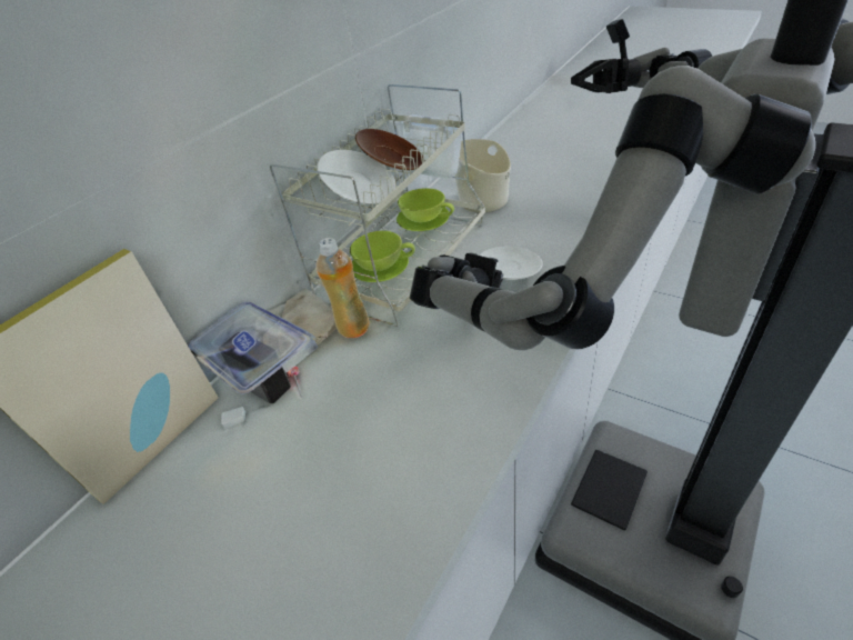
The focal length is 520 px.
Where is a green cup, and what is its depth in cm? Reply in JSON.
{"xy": [414, 202], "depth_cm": 125.4}
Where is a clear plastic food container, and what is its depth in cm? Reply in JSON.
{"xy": [274, 342], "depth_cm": 89.9}
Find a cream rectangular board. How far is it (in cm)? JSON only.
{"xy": [116, 377], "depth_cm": 77.4}
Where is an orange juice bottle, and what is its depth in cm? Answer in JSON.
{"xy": [339, 263], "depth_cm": 92.2}
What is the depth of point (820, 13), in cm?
59.0
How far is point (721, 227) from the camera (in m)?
0.74
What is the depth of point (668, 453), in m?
1.50
